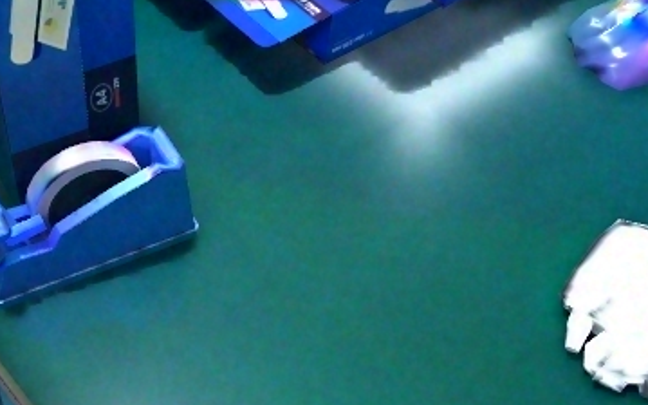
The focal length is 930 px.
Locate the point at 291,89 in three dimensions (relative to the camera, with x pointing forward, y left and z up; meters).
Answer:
(0.991, 0.036, 0.118)

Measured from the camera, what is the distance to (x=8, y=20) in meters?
0.676

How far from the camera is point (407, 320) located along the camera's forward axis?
0.812 m

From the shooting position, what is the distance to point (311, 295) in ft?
2.681

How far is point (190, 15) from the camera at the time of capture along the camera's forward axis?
1055 millimetres

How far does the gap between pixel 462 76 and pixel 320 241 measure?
286 millimetres

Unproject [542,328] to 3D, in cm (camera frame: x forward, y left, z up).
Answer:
(82.5, -18.5, -10.8)

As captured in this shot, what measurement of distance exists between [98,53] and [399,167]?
1.019 feet

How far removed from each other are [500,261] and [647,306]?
125mm

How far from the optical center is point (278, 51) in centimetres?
103.0

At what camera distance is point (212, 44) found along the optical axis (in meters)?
1.026

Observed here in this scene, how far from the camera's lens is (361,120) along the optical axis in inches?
38.27

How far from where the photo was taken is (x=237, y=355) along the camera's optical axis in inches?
30.19
